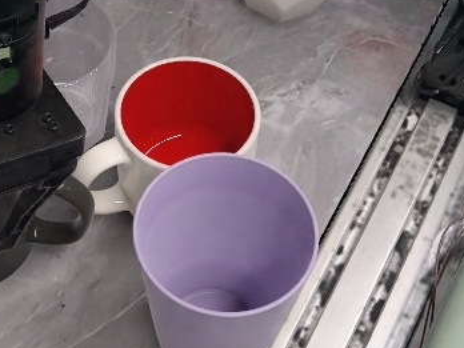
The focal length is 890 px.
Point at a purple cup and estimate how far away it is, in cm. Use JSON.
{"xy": [219, 239], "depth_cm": 49.9}
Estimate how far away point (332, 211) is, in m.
0.576
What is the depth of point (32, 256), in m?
0.556
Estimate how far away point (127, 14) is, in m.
0.683
